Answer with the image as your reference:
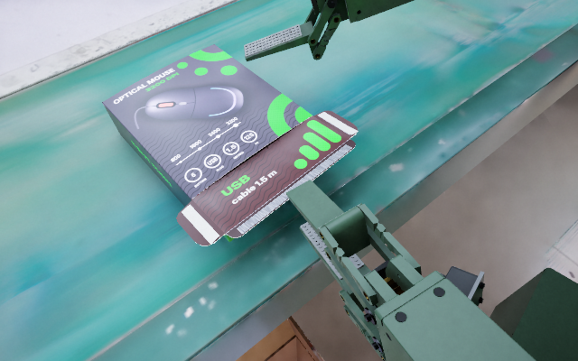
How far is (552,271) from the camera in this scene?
825 millimetres

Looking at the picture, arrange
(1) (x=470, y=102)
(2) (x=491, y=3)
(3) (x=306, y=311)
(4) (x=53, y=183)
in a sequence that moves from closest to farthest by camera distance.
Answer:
(4) (x=53, y=183)
(1) (x=470, y=102)
(2) (x=491, y=3)
(3) (x=306, y=311)

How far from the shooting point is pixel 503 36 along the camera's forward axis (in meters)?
0.574

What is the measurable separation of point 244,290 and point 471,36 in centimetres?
50.8

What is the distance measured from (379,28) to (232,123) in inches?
13.18

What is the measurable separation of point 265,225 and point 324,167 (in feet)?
0.299

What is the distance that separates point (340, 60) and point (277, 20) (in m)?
0.144

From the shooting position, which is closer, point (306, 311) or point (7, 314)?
point (7, 314)

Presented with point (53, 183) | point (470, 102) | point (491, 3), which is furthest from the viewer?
point (491, 3)

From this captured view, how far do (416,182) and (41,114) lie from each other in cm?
48.6

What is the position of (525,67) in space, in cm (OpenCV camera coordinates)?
(33.0, -15.8, 52.7)

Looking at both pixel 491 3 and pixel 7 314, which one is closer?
pixel 7 314

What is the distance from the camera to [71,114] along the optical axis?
1.638 ft

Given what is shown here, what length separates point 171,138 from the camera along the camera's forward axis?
39.0cm

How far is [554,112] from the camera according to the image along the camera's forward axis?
1540mm

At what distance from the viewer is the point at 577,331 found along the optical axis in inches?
29.58

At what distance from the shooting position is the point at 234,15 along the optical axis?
627mm

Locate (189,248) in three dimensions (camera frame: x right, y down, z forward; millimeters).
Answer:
(-101, 69, 380)

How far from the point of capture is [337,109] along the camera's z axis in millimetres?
491

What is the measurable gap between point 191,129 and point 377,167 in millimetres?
210

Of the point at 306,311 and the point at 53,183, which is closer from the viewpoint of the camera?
the point at 53,183

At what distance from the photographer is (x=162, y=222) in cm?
39.9

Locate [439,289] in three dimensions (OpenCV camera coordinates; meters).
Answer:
(0.074, 0.053, 0.185)
